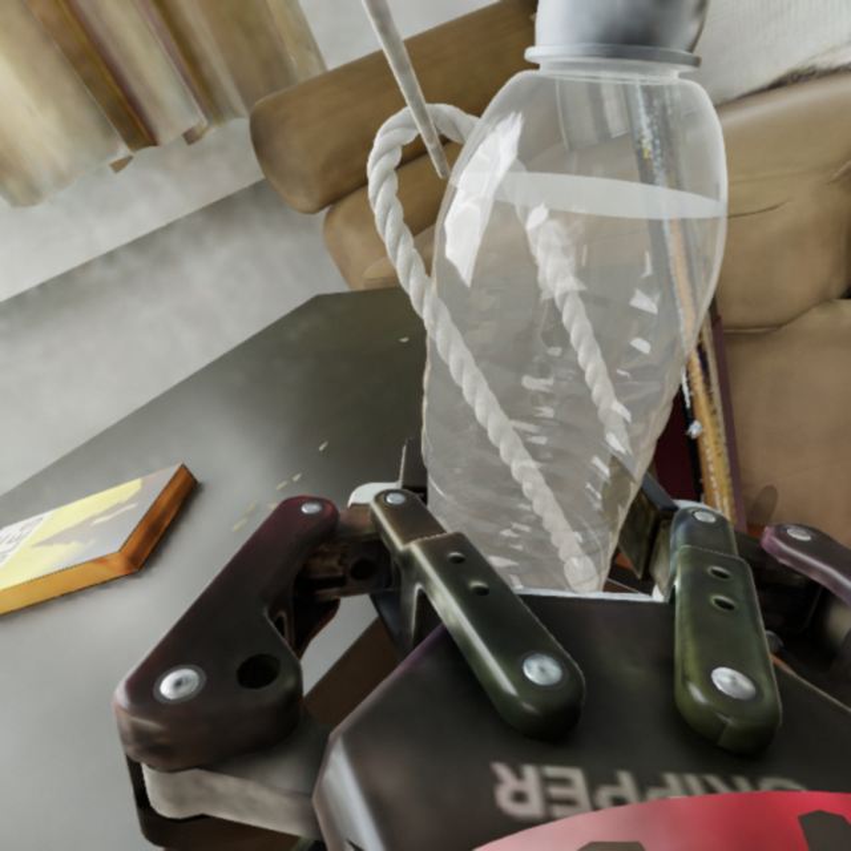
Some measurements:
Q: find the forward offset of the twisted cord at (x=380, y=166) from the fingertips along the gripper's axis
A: Roughly 8.1cm
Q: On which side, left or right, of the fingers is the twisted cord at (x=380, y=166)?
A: Left
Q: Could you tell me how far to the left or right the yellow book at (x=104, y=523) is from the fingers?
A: 24.6cm to the left
